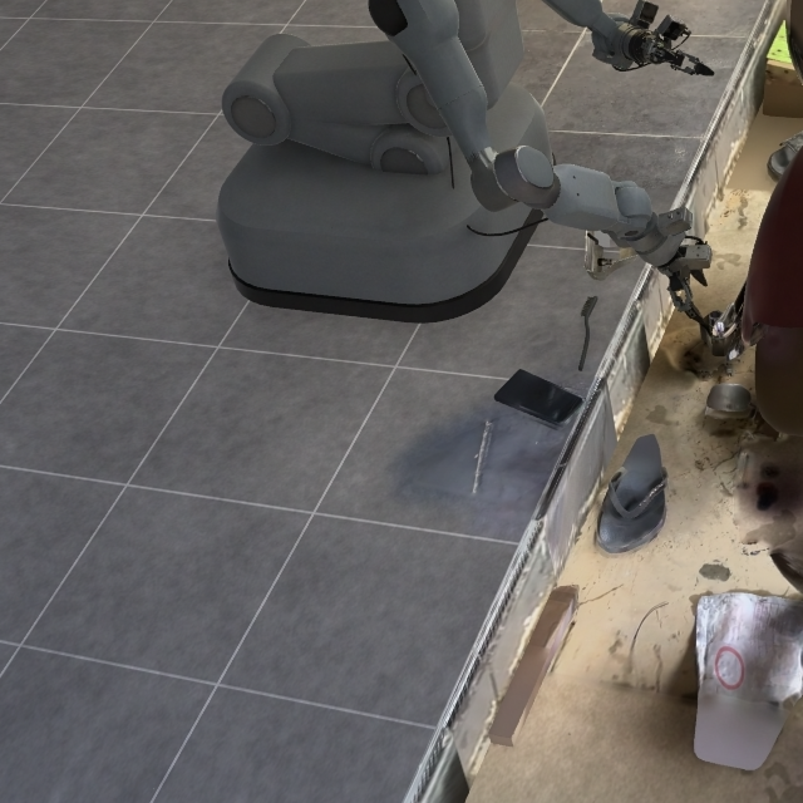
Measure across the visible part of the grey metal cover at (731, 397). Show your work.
Actual span ≈ 8.3 cm
Endpoints: (707, 397), (751, 397)
Span in pixels = 751 - 707 = 44 px
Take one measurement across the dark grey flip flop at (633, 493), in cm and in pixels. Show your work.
Actual span ≈ 11.1 cm
Endpoints: (608, 485), (666, 505)
Span in pixels = √((666 - 608)² + (505 - 485)²) = 61 px
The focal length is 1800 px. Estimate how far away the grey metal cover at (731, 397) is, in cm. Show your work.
Distance from the camera = focal length × actual span / span in pixels = 1800 × 8.3 / 44 = 339.5 cm
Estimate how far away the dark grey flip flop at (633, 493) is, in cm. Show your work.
Distance from the camera = focal length × actual span / span in pixels = 1800 × 11.1 / 61 = 327.5 cm
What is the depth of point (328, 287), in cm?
355.3
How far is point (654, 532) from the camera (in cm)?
327.0
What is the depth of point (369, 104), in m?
3.460
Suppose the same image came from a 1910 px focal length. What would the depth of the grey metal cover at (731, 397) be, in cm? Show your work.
Distance from the camera = focal length × actual span / span in pixels = 1910 × 8.3 / 44 = 360.3 cm
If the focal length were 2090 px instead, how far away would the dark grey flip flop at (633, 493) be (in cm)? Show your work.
Distance from the camera = focal length × actual span / span in pixels = 2090 × 11.1 / 61 = 380.3 cm
